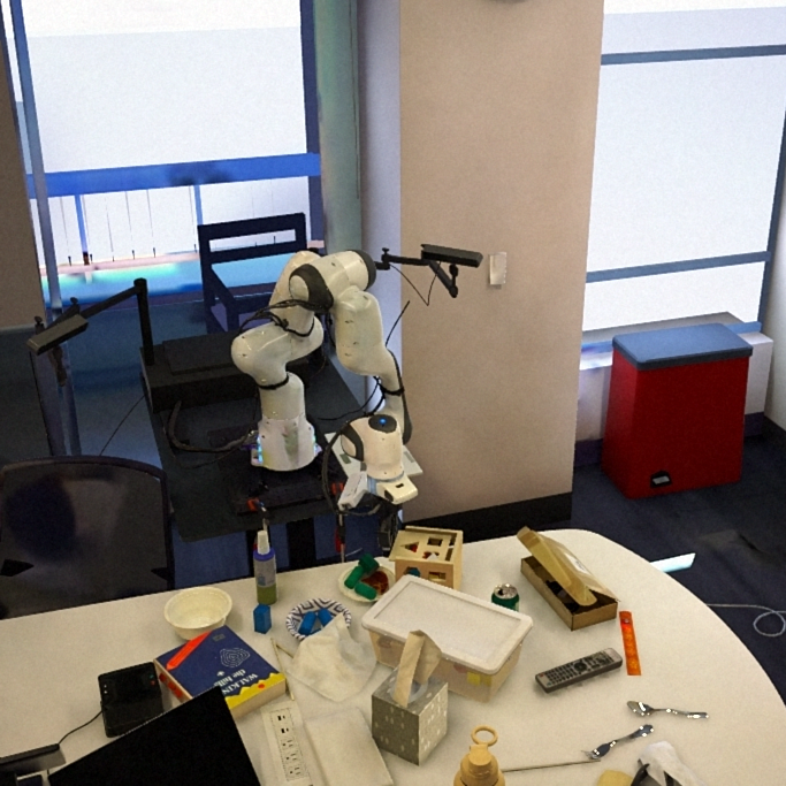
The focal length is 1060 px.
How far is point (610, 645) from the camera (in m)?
2.443
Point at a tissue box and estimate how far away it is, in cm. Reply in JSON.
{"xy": [424, 727], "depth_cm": 208.8}
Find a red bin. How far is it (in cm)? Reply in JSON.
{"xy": [663, 412], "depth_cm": 429.4}
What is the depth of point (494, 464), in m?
4.043
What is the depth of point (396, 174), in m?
3.516
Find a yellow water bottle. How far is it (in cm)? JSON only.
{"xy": [473, 765], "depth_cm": 178.0}
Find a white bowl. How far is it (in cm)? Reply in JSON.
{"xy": [205, 609], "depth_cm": 254.1}
